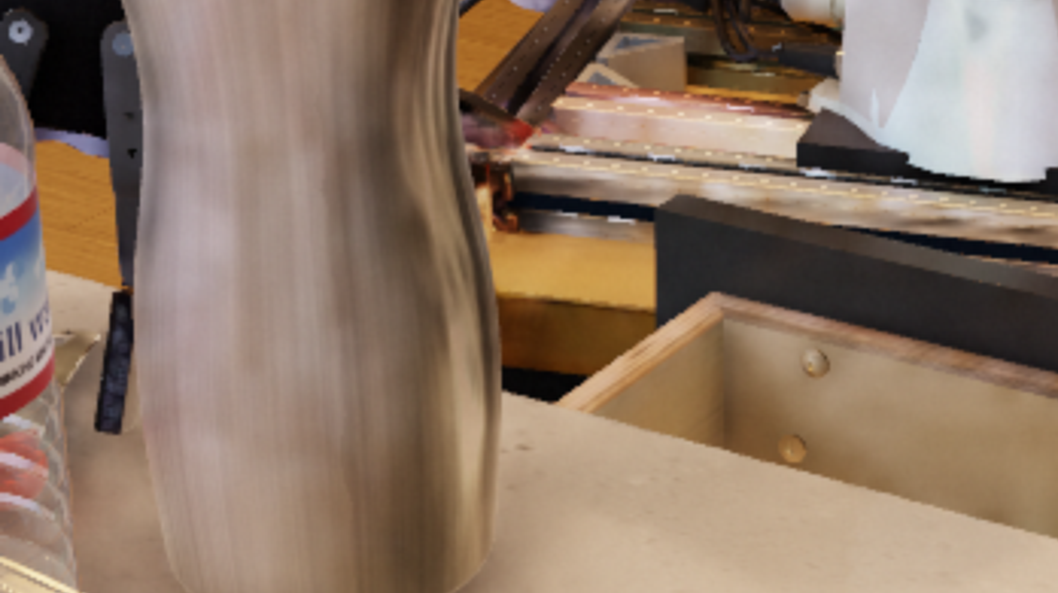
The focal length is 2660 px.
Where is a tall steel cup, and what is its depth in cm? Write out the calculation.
Pixel: (262, 332)
Endpoints: (134, 259), (486, 237)
Span in pixels = √((486 - 134)² + (259 - 237)²) = 353 px
Actual span ≈ 7.8 cm
Distance from the camera = focal length × actual span / span in pixels = 2660 × 7.8 / 353 = 58.8 cm
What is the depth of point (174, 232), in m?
0.580
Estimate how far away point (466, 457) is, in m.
0.614
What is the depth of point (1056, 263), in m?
1.202
